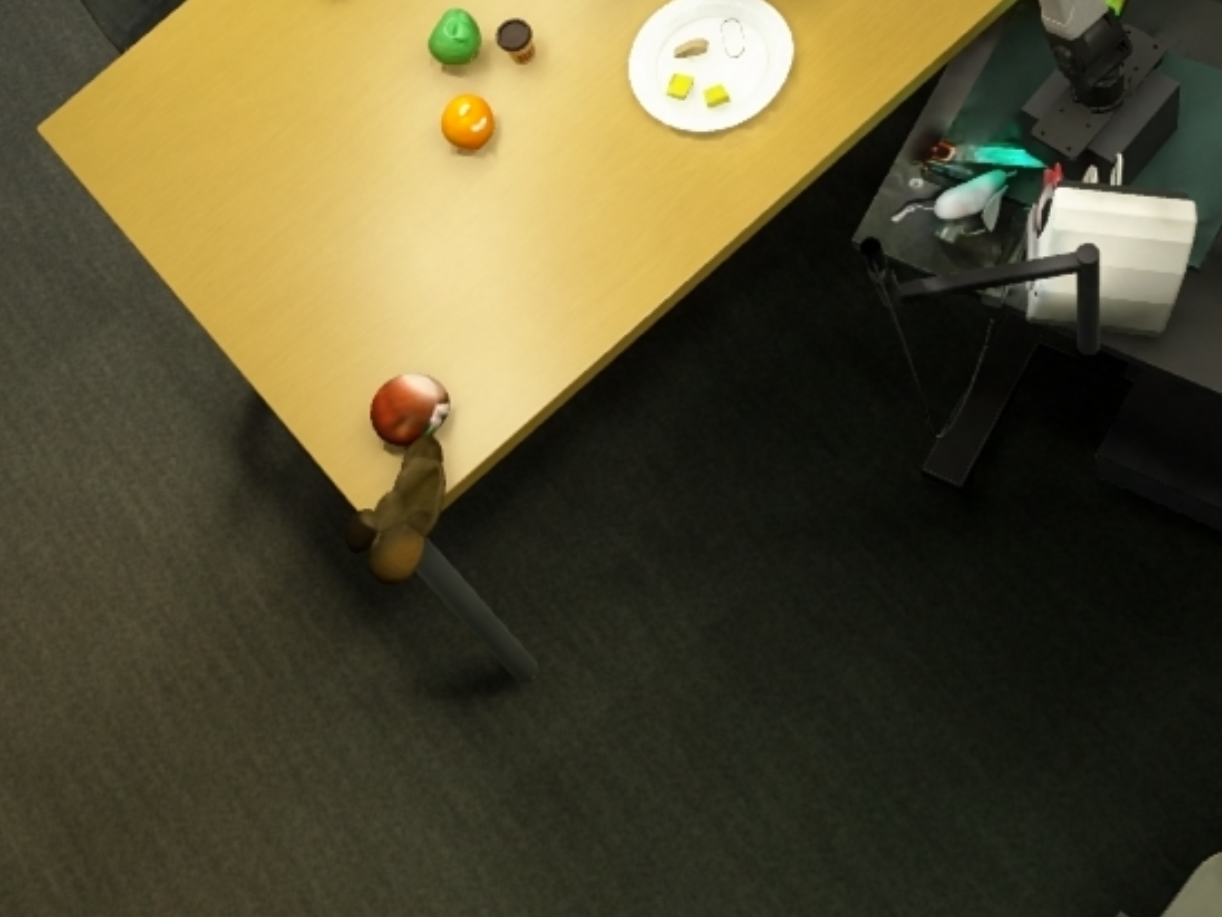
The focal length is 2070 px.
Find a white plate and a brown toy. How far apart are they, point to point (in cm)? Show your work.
White plate: pixel (761, 32), depth: about 285.4 cm
Brown toy: pixel (409, 496), depth: about 263.7 cm
Difference in the image plane: about 78.1 cm
Depth difference = 285.4 - 263.7 = 21.7 cm
Straight-line distance = sqrt(difference in the image plane^2 + depth difference^2) = sqrt(78.1^2 + 21.7^2) = 81.1 cm
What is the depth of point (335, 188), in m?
2.946
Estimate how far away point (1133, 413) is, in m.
3.175
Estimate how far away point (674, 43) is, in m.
2.889
